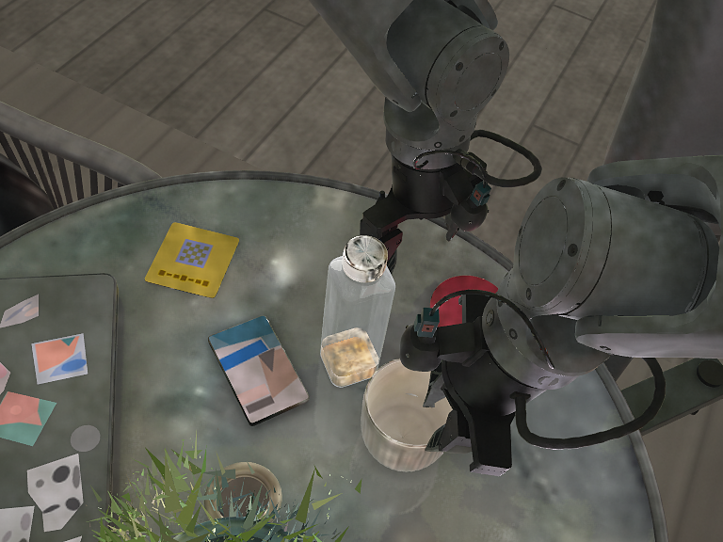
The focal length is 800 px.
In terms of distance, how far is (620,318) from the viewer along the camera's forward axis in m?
0.422

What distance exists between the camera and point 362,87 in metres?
2.156

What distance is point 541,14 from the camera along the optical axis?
8.019 feet

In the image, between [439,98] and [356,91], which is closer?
[439,98]

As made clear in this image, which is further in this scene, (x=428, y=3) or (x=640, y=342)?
(x=428, y=3)

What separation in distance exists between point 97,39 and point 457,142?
1.745m

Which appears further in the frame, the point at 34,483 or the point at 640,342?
the point at 34,483

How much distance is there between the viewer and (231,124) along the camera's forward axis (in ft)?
6.621

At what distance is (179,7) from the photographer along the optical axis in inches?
89.59

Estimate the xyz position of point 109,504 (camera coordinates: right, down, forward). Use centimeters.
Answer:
(-21.5, 20.0, 69.2)

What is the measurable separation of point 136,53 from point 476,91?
1.712 meters

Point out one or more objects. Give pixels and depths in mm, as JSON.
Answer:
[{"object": "clear bottle", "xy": [348, 344], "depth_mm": 726}, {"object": "potted plant", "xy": [249, 524], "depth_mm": 604}, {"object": "small colourful slab", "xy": [275, 380], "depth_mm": 790}, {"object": "small yellow card", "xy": [211, 257], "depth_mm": 876}, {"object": "chair", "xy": [91, 158], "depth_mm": 963}, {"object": "silver bottle cap", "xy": [368, 256], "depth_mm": 658}]

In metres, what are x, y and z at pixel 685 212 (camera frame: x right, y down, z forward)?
(0.192, -0.035, 0.467)

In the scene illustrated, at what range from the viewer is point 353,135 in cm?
204.2

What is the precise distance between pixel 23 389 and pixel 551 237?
1.731 ft

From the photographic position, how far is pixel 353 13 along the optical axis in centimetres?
58.1

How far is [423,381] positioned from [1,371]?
1.277ft

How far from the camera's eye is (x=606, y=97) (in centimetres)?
223.9
